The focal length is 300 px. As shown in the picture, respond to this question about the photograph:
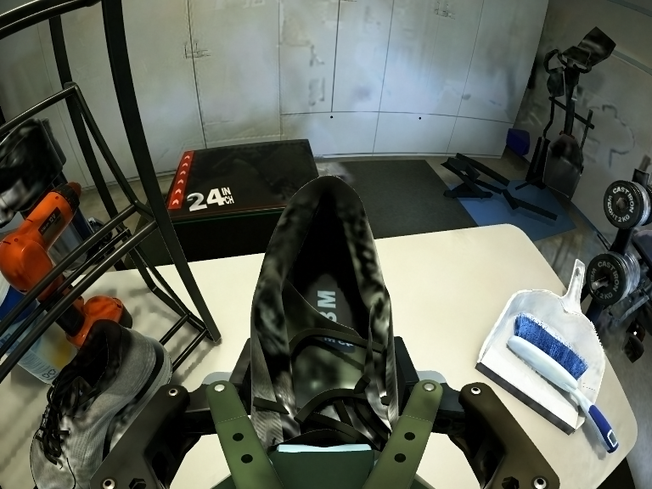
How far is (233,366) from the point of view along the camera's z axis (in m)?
0.388

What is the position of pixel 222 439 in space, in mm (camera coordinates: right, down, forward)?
(-31, 59, 73)

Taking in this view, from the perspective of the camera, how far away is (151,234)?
1.727 meters

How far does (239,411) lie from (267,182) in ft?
4.317

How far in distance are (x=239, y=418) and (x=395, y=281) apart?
457 millimetres

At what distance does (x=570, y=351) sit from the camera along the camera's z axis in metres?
0.364

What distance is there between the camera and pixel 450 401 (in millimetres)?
98

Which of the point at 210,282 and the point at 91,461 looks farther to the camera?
the point at 210,282

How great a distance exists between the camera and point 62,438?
0.172 m

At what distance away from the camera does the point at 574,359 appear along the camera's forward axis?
0.347 metres

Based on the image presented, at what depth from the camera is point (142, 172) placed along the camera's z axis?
0.649 feet

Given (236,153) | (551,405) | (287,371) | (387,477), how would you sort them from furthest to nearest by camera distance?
(236,153) → (551,405) → (287,371) → (387,477)

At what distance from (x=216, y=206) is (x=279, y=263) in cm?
115.7

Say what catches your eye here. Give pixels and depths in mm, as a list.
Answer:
- black rack (109, 14): 111 mm

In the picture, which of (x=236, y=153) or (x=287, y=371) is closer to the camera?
(x=287, y=371)

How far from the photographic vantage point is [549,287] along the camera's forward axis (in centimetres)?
51.1

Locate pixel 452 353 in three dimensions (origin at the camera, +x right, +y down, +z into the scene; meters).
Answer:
(0.198, 0.171, 0.415)

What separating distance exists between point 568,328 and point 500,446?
0.538 metres
